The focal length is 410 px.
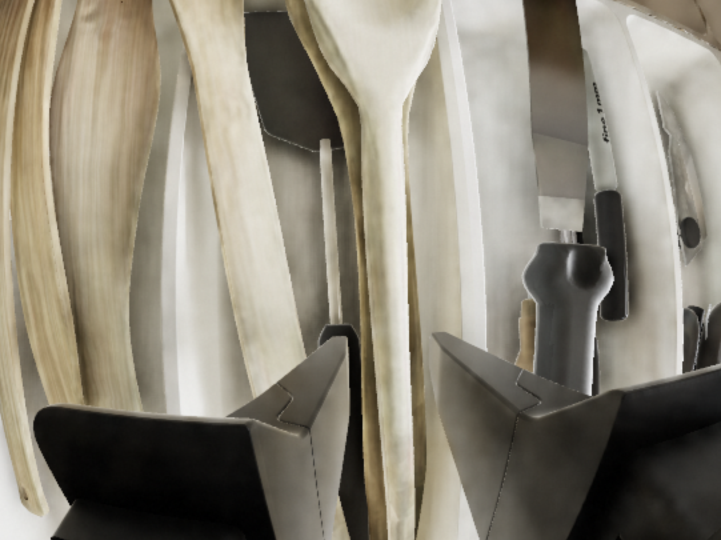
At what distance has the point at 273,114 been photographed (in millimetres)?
151

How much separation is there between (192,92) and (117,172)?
0.04 metres

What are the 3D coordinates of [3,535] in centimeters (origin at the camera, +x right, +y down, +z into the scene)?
(-14.2, 10.8, 9.6)

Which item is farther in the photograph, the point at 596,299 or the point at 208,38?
the point at 596,299

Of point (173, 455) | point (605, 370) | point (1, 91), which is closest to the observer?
point (173, 455)

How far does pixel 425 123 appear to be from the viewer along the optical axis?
5.51 inches

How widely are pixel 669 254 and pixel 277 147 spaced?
0.550 ft

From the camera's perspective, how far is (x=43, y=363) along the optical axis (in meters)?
0.11

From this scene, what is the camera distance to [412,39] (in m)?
0.11

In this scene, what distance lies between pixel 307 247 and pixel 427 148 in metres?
0.06

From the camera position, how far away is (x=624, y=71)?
149 millimetres

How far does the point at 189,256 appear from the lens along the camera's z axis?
0.12 meters

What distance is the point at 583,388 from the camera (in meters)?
0.13

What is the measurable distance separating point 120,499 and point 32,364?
14.9 centimetres

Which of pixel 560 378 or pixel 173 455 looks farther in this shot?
pixel 560 378

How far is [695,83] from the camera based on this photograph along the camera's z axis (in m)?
0.18

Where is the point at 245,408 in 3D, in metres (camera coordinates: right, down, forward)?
(-0.019, 0.023, 0.063)
